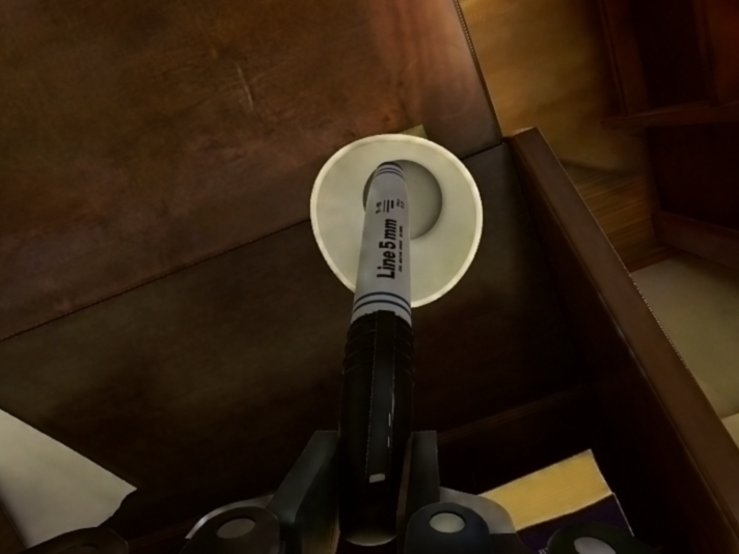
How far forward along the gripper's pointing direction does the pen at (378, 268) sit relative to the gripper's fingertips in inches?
1.0
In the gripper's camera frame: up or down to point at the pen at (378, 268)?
up
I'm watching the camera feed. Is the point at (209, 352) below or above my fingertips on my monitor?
above
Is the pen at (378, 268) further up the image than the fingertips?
yes
